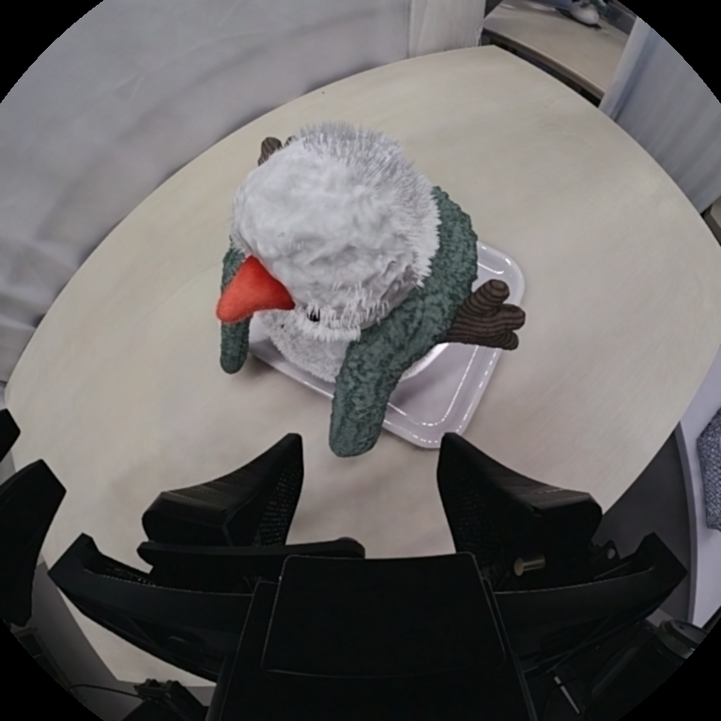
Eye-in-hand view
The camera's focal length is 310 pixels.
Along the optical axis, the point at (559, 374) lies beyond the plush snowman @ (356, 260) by 14.1 centimetres.
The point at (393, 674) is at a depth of 1.5 centimetres.
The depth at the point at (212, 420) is 28.1 centimetres.
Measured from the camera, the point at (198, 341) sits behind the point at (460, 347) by 4.2 centimetres.
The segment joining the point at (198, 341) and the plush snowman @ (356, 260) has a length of 26.2 centimetres.
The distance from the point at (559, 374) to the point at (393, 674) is 29.8 centimetres.
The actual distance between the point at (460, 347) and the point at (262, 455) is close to 20.8 centimetres.
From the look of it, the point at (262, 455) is 9.4 centimetres from the camera.
